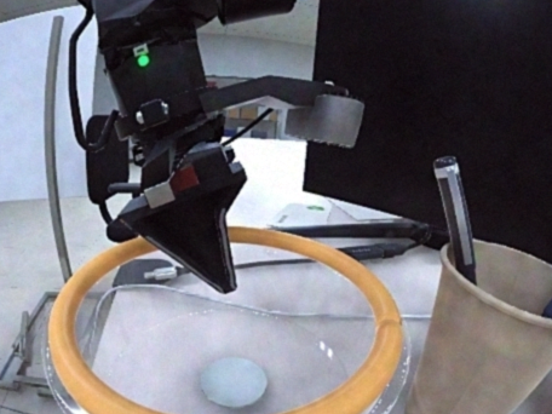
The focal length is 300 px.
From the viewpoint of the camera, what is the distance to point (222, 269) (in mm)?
170

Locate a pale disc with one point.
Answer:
[247,389]

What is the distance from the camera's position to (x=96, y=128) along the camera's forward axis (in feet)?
3.683

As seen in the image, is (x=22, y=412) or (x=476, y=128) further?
(x=22, y=412)

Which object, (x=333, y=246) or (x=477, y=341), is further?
(x=333, y=246)

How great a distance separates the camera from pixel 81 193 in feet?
3.930

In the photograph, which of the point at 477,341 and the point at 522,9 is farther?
the point at 522,9

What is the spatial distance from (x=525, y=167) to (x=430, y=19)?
0.183 metres

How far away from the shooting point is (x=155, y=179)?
0.093 m

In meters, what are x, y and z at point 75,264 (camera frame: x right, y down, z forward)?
(-1.329, 0.343, 1.653)

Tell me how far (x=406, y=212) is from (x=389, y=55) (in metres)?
0.180

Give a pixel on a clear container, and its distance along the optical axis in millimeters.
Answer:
(134, 333), 163 millimeters

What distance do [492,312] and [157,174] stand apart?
0.389 ft

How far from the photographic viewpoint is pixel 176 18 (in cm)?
13.3

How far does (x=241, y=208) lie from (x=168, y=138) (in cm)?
33.4

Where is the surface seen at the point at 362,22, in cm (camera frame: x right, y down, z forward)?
(9.7, -22.2, 30.1)

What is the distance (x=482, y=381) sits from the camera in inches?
3.07

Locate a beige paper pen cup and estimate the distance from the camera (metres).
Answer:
(477, 385), 0.079 metres

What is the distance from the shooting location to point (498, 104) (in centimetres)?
22.6

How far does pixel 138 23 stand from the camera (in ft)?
0.391
